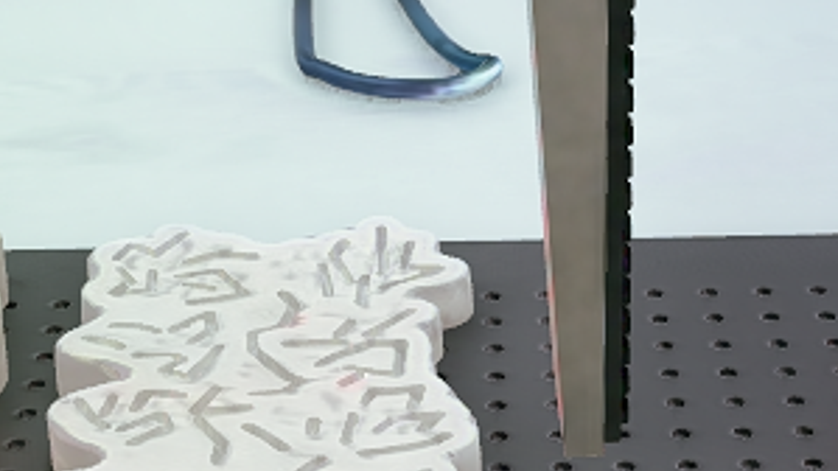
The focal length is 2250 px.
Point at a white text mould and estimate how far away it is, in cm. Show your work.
Position in the image: (329, 379)
Edge pixels: (48, 412), (476, 421)
Apparent span = sqrt((476 - 48)^2 + (421 - 412)^2) = 428 px
Real span: about 9.0 cm
Distance from the camera = focal length * real span / apparent span = 2250 * 9.0 / 428 = 47.3 cm
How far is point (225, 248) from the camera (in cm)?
54.2
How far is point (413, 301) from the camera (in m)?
0.514
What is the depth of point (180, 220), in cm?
59.2
